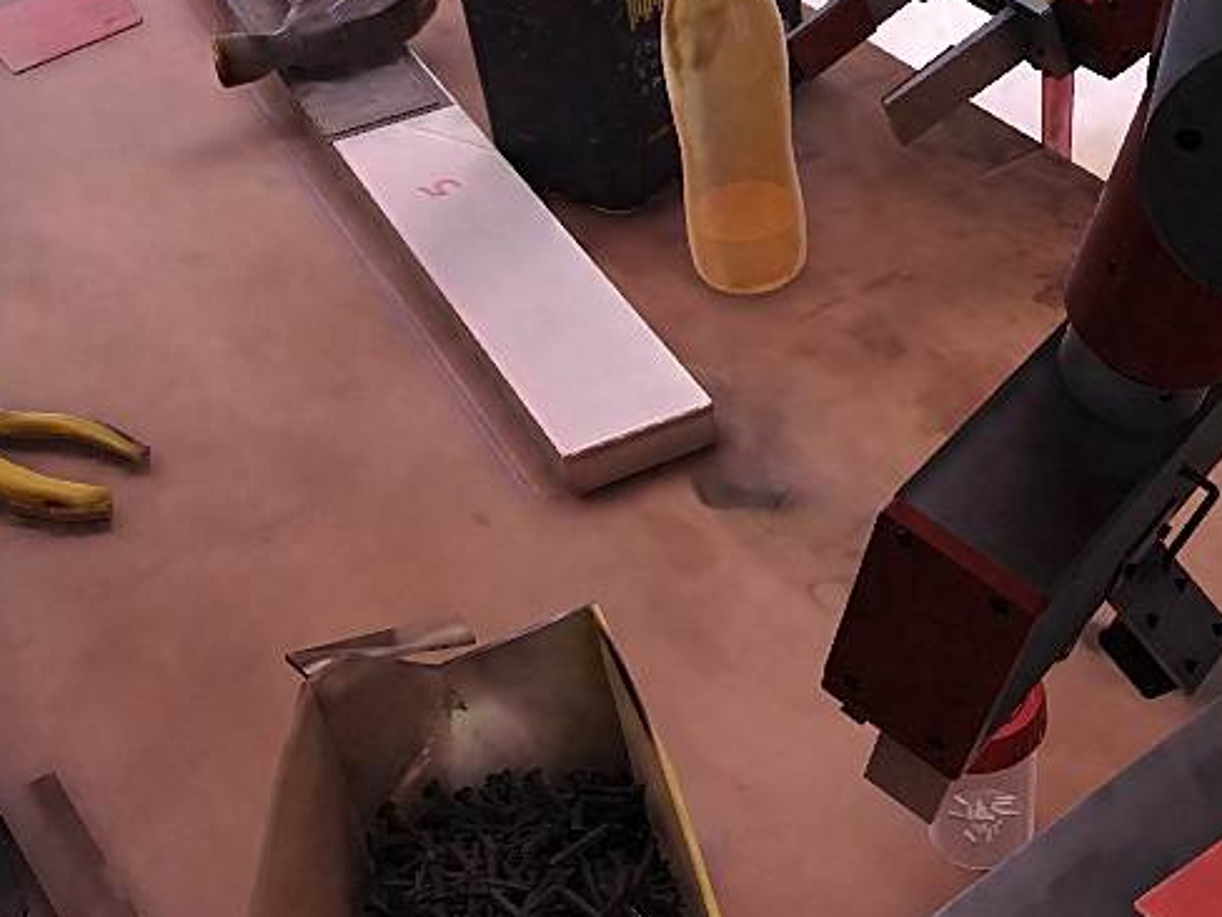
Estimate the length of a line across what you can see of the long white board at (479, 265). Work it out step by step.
True span ≈ 6.9 cm
Edges: (430, 302), (552, 213)
Apparent span = √((552 − 430)² + (302 − 213)²) = 151 px
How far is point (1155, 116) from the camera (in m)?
0.317
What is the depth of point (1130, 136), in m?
0.429
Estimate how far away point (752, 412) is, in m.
0.818
